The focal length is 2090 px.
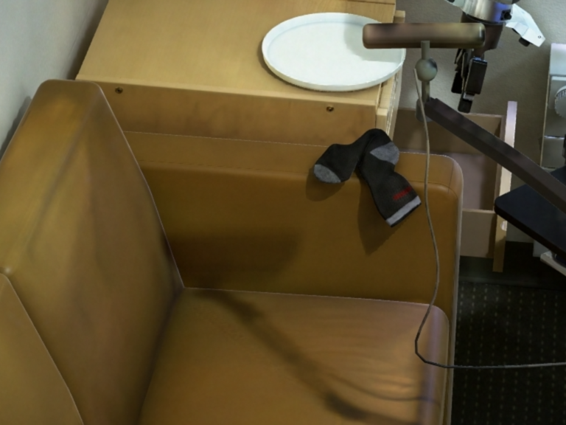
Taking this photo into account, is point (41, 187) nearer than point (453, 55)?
Yes

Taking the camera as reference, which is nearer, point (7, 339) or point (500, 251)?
point (7, 339)

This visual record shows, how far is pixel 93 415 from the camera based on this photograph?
10.634 feet

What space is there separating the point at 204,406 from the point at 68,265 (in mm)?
361

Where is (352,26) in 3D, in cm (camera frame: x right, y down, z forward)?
(13.0, -34.7, 390.7)

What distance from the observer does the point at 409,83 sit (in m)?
4.229

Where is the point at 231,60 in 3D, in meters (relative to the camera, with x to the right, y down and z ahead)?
(-0.095, -0.276, 3.813)

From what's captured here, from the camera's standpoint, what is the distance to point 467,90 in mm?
3578

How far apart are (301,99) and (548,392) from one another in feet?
2.908

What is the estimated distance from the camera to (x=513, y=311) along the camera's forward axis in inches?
172.81

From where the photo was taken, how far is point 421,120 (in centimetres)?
299.3

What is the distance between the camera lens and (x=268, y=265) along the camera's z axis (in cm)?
369.3

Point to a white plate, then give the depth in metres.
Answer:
[343, 60], 3.800 metres

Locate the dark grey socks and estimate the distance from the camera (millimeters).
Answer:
(383, 151), 3587 millimeters

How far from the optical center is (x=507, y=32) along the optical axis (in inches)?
162.69

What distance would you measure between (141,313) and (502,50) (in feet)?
3.495

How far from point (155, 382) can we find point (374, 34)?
837 millimetres

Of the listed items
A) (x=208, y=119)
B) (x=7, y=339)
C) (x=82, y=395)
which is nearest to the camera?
(x=7, y=339)

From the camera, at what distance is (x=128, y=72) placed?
12.374 ft
